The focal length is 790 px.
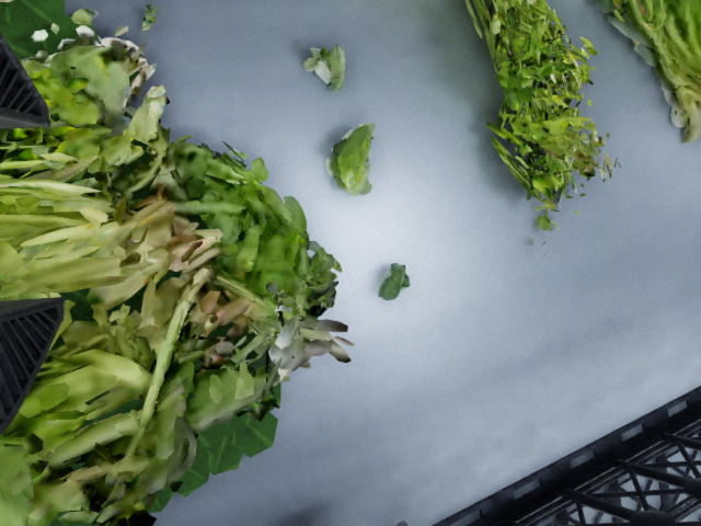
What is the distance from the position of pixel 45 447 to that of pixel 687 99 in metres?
0.401

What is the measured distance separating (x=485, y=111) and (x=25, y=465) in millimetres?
275

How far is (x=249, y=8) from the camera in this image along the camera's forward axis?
12.97 inches

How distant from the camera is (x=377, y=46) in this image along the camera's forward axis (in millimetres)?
364

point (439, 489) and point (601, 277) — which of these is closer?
point (439, 489)

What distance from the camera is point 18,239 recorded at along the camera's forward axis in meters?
0.244

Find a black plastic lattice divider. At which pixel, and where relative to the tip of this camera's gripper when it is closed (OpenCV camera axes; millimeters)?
(576, 480), offset (207, 126, 245)

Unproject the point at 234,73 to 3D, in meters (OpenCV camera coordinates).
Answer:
(-0.048, -0.078, 0.327)

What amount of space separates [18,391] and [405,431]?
23.8cm

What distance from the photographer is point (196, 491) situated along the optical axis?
12.74 inches

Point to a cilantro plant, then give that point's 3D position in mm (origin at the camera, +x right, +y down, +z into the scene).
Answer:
[639, 31], at (160, -129, 442)

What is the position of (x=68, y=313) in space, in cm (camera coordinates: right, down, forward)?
(-8.9, 1.6, 25.0)

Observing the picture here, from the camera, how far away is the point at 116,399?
251 millimetres

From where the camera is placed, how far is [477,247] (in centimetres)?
40.0

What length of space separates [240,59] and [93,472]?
175mm

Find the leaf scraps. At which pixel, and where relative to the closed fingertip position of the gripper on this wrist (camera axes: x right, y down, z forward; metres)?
(333, 68), offset (0.075, -0.078, 0.149)

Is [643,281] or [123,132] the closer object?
[123,132]

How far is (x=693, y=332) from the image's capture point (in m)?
0.498

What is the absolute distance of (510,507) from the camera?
41.4 cm

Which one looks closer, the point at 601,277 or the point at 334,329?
the point at 334,329
